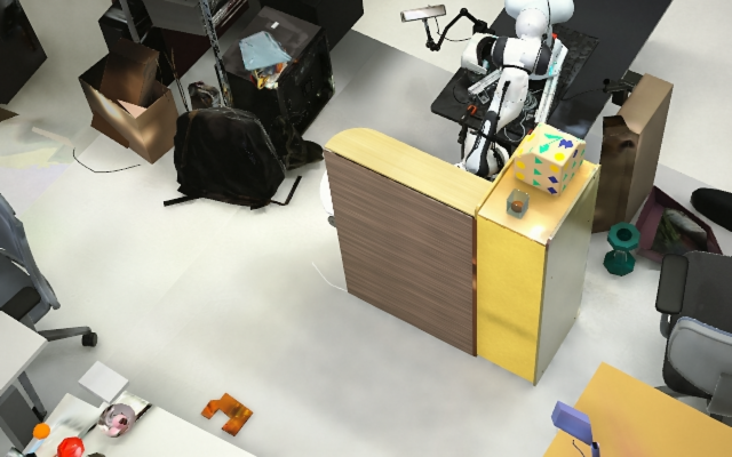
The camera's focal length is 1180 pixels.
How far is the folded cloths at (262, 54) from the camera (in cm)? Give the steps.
Actual size ≈ 22.7 cm
Edges: (252, 35), (277, 79)
Size in the image = √((277 - 252)² + (79 - 35)²) = 51 px
Distance from the camera = focal length · actual size / size in the image = 1180 · 22.7 / 51 = 525.2 cm
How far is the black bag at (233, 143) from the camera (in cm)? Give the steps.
Actual size ≈ 44.0 cm
Edges: (232, 204), (235, 108)
Size in the image = √((235 - 232)² + (204 - 108)²) = 96 px
Distance from the camera = focal length · actual size / size in the image = 1180 · 44.0 / 96 = 540.8 cm
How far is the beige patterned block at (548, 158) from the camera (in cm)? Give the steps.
Actual size ≈ 20.9 cm
Edges: (536, 187), (561, 131)
Size in the image = √((561 - 536)² + (187 - 131)²) = 61 px
Distance from the camera = focal length · actual size / size in the image = 1180 · 20.9 / 61 = 404.3 cm
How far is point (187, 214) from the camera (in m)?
5.358
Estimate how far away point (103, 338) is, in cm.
501.3
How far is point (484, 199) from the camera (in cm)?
401.2
